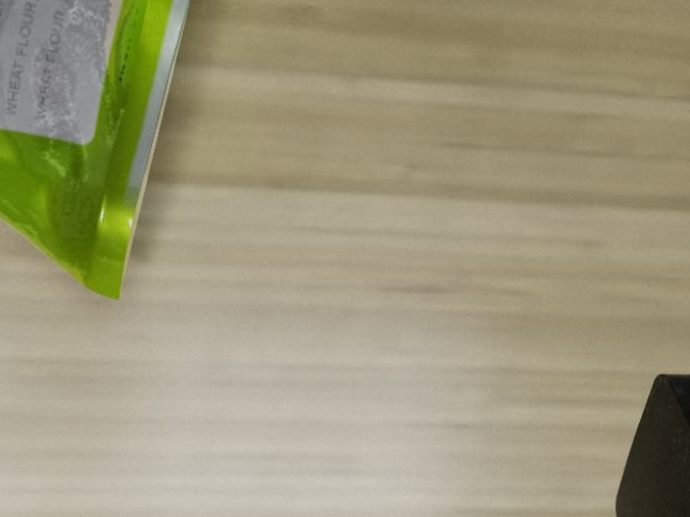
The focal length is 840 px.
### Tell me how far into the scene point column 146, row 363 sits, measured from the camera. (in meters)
0.258 m

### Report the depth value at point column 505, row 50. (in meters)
0.255 m

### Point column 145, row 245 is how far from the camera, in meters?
0.249 m

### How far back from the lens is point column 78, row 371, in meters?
0.255 m

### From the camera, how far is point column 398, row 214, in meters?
0.261 m

